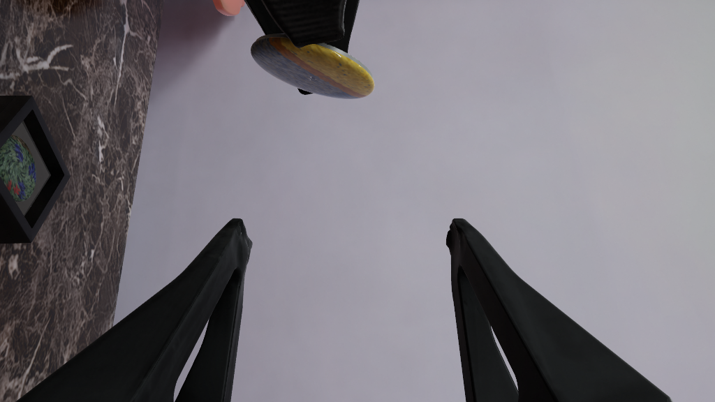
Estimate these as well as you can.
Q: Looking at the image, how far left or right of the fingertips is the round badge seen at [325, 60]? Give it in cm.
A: left: 0.8 cm
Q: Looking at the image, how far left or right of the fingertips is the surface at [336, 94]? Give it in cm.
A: left: 0.5 cm
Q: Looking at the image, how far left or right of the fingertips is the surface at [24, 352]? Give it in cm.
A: left: 23.0 cm
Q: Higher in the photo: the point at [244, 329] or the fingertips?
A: the fingertips
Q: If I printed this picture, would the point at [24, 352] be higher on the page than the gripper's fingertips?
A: no
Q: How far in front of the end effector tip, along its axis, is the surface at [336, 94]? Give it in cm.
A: 5.6 cm
